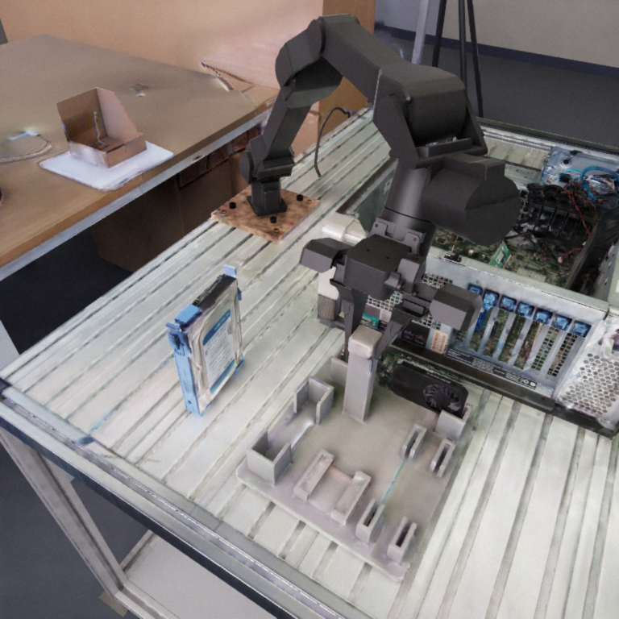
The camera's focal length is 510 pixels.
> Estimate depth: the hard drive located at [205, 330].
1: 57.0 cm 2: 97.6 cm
1
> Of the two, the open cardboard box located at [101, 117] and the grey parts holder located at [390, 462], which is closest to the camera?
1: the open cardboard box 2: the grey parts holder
2
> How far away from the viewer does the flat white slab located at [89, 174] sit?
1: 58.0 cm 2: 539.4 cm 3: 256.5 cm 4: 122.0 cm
4
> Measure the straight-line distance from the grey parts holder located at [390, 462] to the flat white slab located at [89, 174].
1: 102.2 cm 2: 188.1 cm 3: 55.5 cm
1
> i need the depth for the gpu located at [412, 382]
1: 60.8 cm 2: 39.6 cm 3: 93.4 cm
1
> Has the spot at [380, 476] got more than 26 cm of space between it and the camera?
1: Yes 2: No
1
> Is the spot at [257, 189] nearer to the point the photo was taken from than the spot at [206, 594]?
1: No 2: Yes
2
